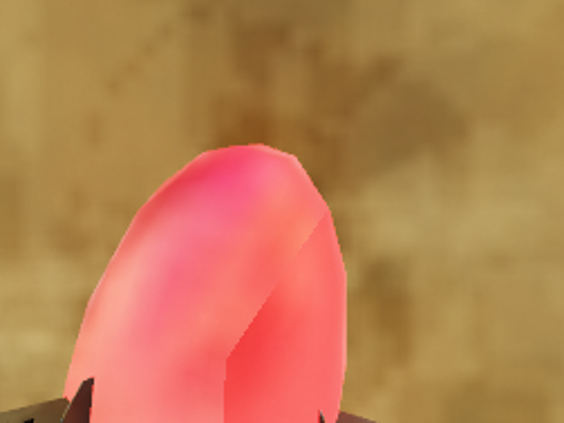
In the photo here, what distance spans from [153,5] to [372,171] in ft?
0.234

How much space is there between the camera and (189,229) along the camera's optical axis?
9.5cm

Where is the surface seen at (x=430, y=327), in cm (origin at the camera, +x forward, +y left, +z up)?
(19.2, -4.0, -3.2)

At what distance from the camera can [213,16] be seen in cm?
16.6

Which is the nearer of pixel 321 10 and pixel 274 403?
pixel 274 403

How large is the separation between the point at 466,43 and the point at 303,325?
4.13 inches

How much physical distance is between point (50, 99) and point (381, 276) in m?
0.102

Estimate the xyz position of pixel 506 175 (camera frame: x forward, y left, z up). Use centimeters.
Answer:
(17.9, -5.7, 0.9)

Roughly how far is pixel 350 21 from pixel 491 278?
0.257 ft

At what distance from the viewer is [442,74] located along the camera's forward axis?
6.74 inches

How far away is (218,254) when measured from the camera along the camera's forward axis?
92mm

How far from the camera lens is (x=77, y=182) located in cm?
17.9

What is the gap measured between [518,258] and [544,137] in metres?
0.033

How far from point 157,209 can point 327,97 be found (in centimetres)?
8.3

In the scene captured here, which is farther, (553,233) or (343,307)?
(553,233)

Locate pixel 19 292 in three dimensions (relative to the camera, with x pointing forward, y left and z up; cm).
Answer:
(18.9, 7.7, -2.4)

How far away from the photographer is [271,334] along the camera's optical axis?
0.090 meters

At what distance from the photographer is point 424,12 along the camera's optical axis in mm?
166

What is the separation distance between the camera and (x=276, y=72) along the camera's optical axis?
0.171 meters

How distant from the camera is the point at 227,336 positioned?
8.9 cm
